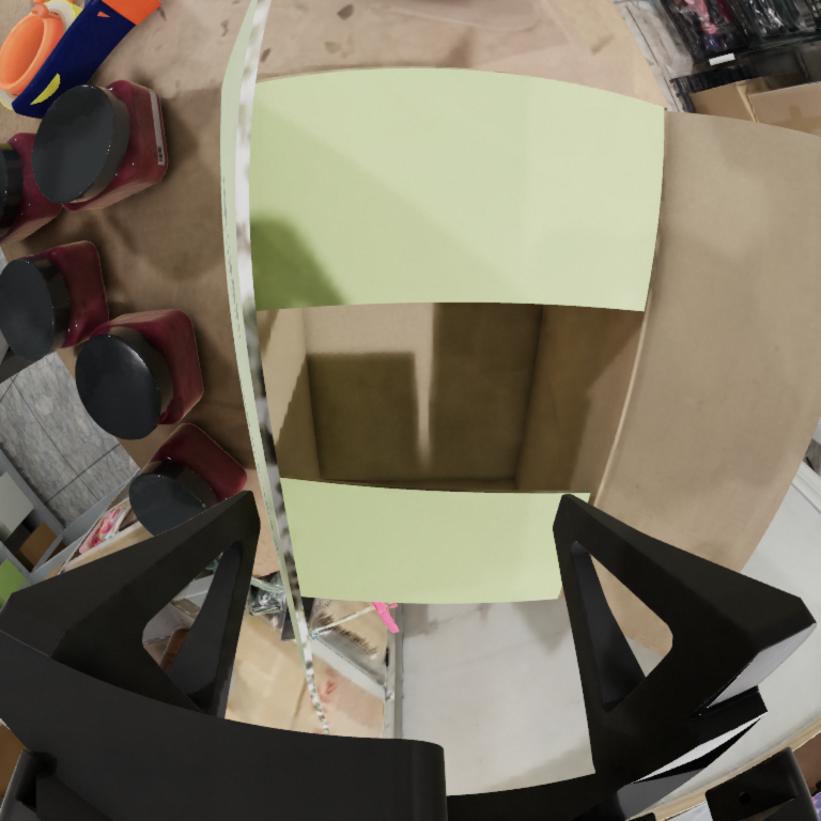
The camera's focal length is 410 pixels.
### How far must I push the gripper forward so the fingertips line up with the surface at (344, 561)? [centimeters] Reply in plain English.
The along-axis distance from the fingertips to the surface at (344, 561) works out to 7.1 centimeters.

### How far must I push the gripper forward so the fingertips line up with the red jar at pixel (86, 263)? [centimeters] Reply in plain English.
The along-axis distance from the fingertips to the red jar at pixel (86, 263) works out to 18.2 centimeters.

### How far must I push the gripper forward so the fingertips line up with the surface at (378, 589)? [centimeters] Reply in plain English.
The along-axis distance from the fingertips to the surface at (378, 589) works out to 7.0 centimeters.

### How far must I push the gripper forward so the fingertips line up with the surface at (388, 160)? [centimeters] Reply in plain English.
The along-axis distance from the fingertips to the surface at (388, 160) works out to 6.9 centimeters.

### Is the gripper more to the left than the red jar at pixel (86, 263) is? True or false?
False.

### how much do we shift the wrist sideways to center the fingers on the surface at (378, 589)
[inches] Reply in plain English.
Centering the tool tip on the surface at (378, 589) calls for a sideways translation of 0.7 inches left.

